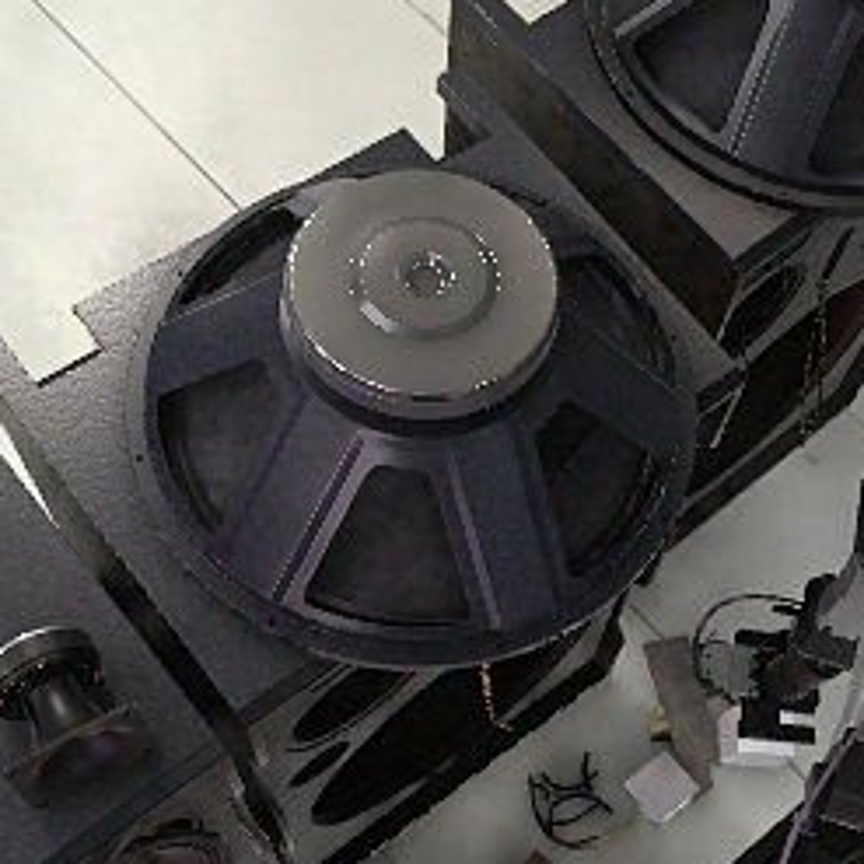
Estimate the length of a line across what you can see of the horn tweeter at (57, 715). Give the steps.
Actual span ≈ 11.7 cm
Edges: (17, 640), (93, 782)
Apparent span = √((93 − 17)² + (782 − 640)²) = 161 px
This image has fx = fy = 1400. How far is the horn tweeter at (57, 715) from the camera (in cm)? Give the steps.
Depth = focal length × actual span / apparent span = 1400 × 11.7 / 161 = 101.7 cm
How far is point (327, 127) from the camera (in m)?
2.292
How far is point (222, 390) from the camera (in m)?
1.092
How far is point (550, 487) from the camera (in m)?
1.087
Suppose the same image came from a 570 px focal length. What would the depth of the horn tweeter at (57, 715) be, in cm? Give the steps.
Depth = focal length × actual span / apparent span = 570 × 11.7 / 161 = 41.4 cm
